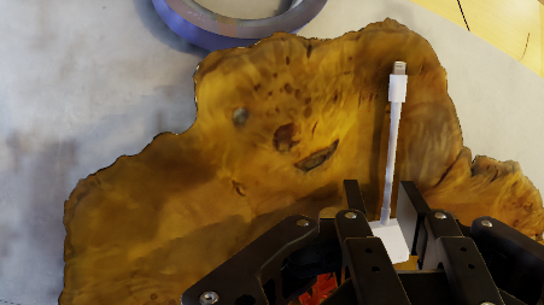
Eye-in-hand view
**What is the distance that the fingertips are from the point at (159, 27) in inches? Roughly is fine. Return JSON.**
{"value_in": 6}

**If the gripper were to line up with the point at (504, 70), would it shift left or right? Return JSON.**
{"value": "right"}

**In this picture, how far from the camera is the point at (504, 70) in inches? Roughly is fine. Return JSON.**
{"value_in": 9}

